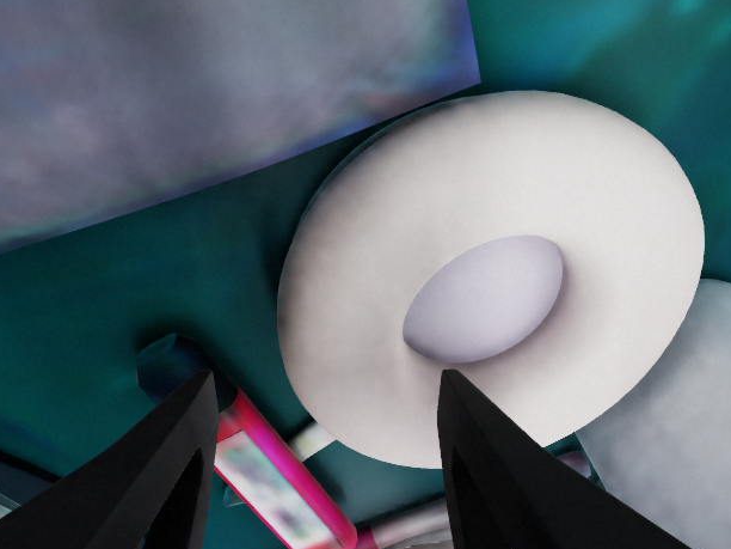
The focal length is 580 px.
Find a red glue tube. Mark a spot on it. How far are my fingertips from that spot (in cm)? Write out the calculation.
Where the fingertips would meet: pixel (327, 393), depth ≈ 11.7 cm
Red glue tube: pixel (309, 519), depth ≈ 16.2 cm
Ahead = object depth − fingertip depth = 16.2 − 11.7 = 4.5 cm
Right of the fingertips ≈ -0.4 cm
Down from the fingertips ≈ 4.5 cm
Total distance = √(ahead² + right² + down²) = √(4.5² + (-0.4)² + 4.5²) = 6.4 cm
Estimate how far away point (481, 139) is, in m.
0.102
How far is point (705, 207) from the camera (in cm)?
14.7
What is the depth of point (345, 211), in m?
0.107
